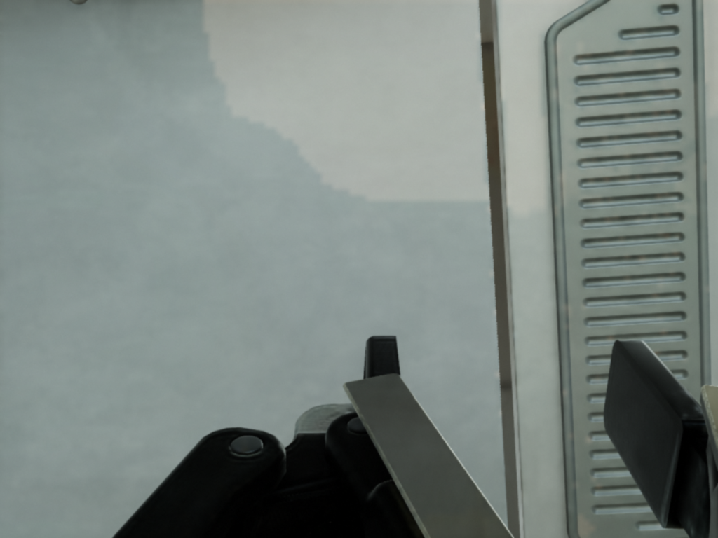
How far is pixel (533, 408) from me, looking through this camera? (Unit: centimeters)
Answer:
24.6 cm
How far apart are pixel (133, 291) and pixel (119, 420) in real space, point to point? (Unit: centimeters)
Answer:
4.3 cm
I need to know which of pixel (674, 461) and pixel (535, 459) is farther from the camera.
Answer:
Pixel (535, 459)
How far does the camera sit from pixel (133, 291)? (Unit: centimeters)
Answer:
24.7 cm
Depth of pixel (119, 420) from the viewer? (Unit: centimeters)
Answer:
25.2 cm
What's the depth of pixel (343, 392) in this frame? (Unit: centimeters)
Answer:
24.6 cm
